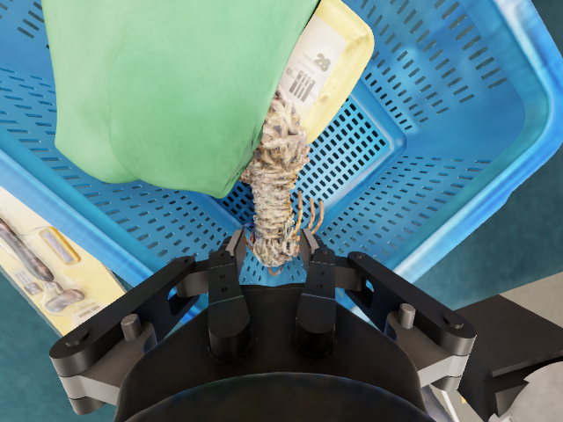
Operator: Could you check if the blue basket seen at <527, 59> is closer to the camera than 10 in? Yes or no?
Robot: Yes.
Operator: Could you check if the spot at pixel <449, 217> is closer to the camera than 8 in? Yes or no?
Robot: Yes.
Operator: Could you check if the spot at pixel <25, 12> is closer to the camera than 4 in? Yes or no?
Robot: No.
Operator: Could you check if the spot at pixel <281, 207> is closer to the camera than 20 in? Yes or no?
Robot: Yes.
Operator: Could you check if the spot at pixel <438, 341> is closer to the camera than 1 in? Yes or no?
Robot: No.
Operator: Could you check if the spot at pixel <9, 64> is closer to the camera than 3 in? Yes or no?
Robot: No.
